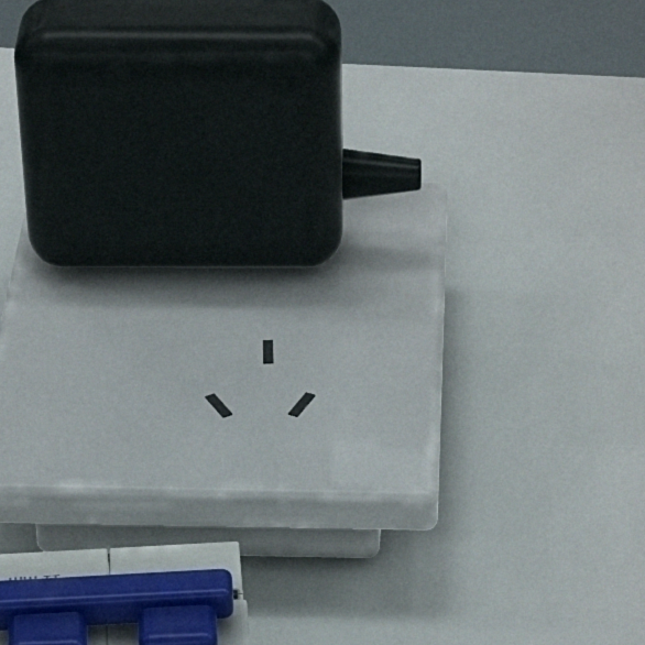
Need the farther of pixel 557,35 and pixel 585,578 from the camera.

pixel 557,35

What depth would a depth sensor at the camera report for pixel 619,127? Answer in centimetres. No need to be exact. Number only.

68

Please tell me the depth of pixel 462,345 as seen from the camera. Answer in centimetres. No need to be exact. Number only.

62

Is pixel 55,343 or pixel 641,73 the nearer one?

pixel 55,343

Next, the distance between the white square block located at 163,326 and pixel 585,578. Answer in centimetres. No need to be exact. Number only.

9

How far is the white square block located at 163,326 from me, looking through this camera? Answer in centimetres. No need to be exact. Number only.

59

